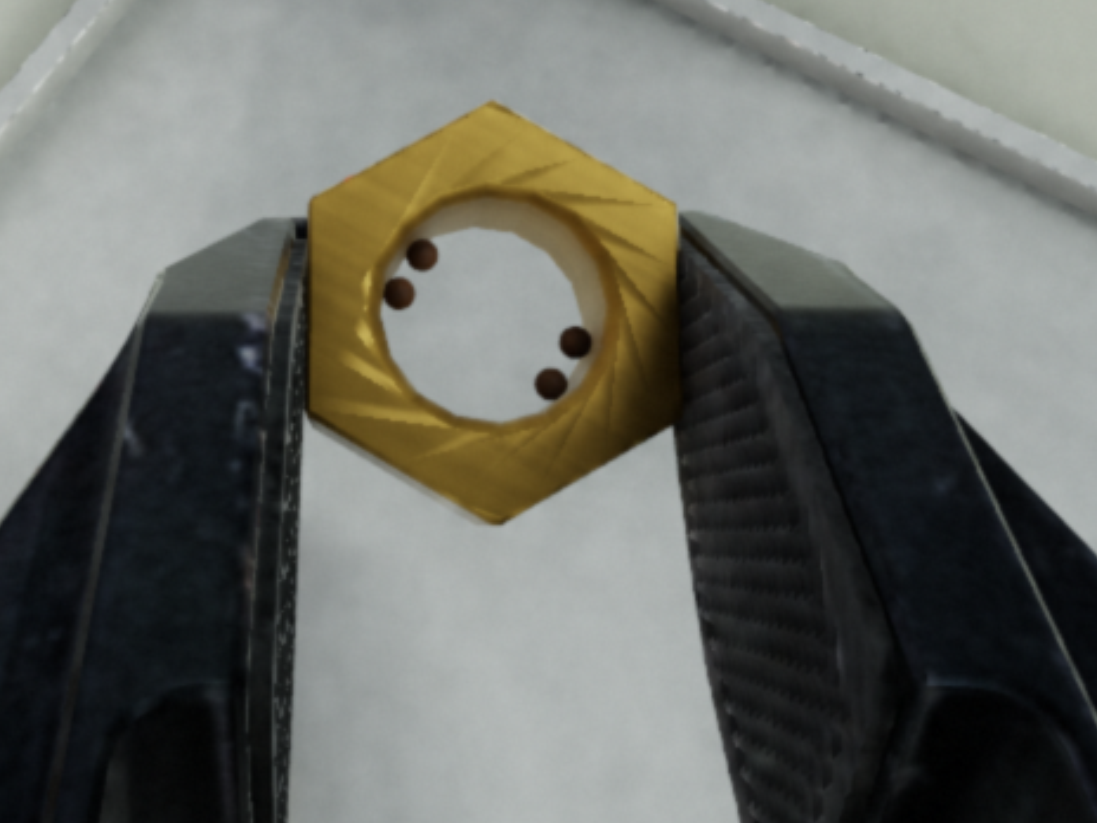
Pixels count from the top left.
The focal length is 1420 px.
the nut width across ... 29 millimeters
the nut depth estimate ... 99 millimeters
